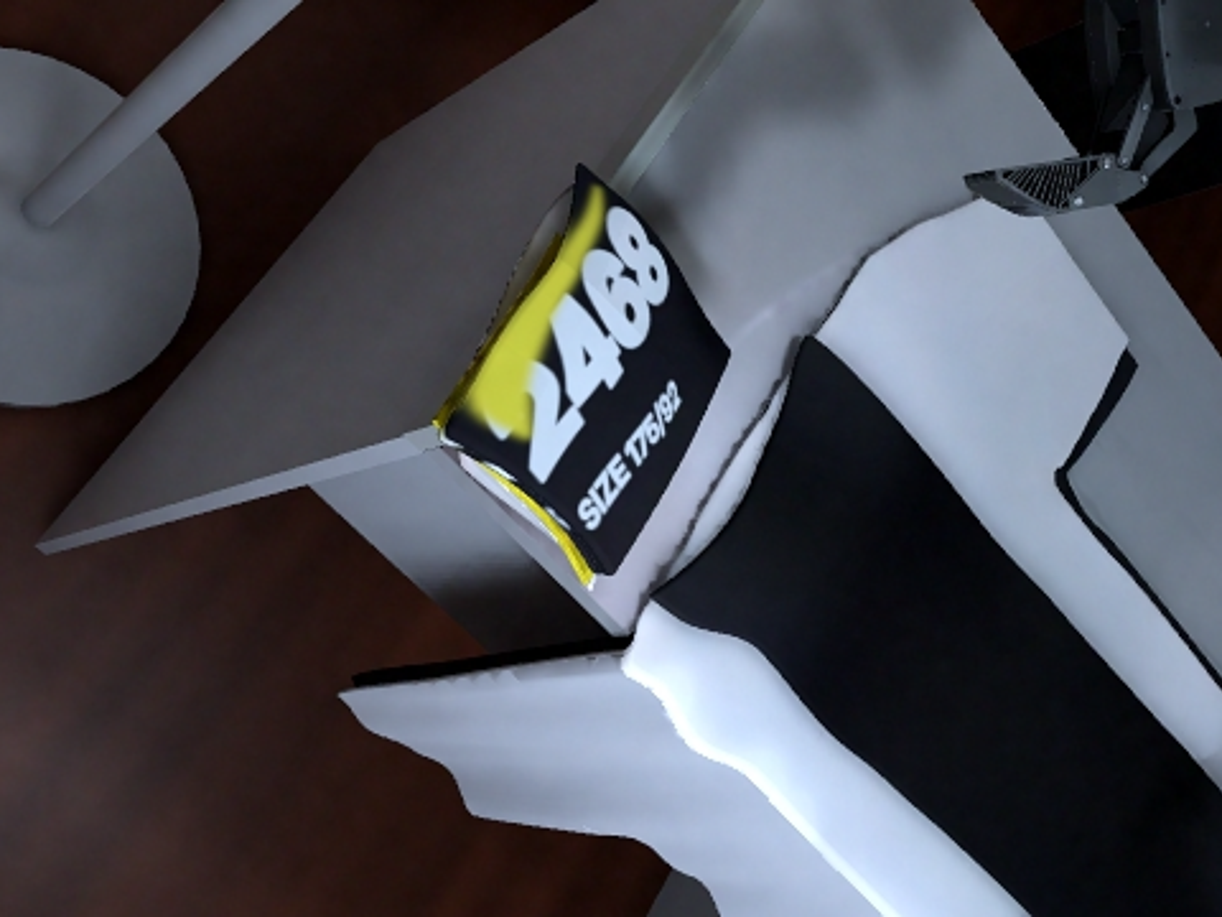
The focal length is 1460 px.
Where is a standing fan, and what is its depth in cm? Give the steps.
Location: (3, 215)
Edge pixels: (47, 56), (106, 391)
Apparent size = sqrt((106 - 47)^2 + (391 - 56)^2) = 340 px
True size: about 32.5 cm
Distance = focal length * true size / apparent size = 1460 * 32.5 / 340 = 139.6 cm
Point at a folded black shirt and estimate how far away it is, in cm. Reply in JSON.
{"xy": [599, 424], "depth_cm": 76.3}
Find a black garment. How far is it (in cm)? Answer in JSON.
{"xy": [882, 678], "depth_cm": 92.4}
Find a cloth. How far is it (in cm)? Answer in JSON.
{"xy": [1111, 393], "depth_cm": 113.4}
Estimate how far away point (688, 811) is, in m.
0.941
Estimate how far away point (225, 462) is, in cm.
103.7
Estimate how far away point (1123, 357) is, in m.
1.150
